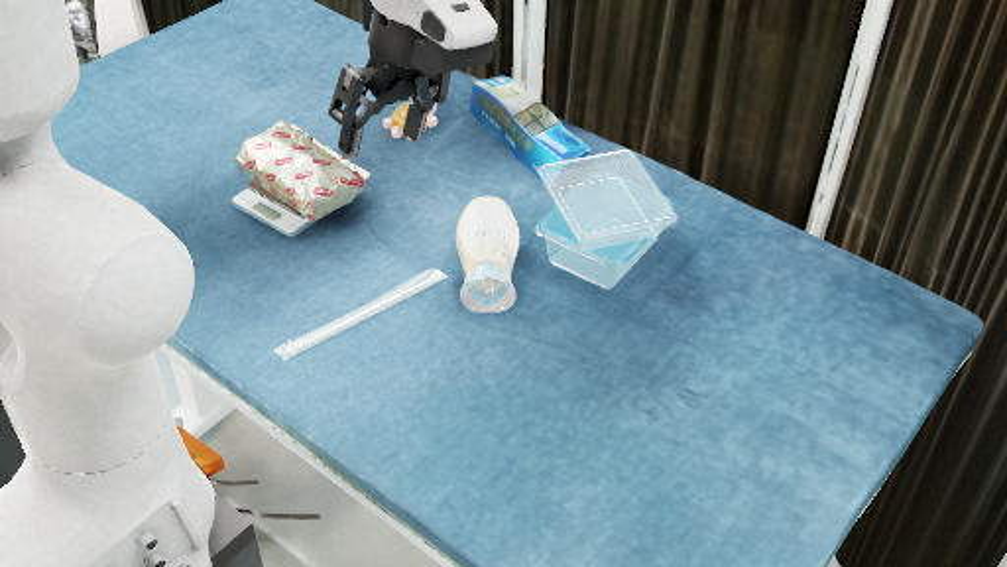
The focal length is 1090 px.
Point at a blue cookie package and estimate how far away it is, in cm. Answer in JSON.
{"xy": [522, 113], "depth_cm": 139.8}
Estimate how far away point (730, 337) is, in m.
1.172
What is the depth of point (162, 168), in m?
1.378
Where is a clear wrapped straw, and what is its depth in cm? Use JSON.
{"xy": [392, 300], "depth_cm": 119.4}
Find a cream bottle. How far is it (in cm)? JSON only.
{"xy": [476, 243], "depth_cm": 121.1}
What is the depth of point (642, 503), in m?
1.013
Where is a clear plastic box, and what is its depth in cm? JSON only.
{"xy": [616, 189], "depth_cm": 121.4}
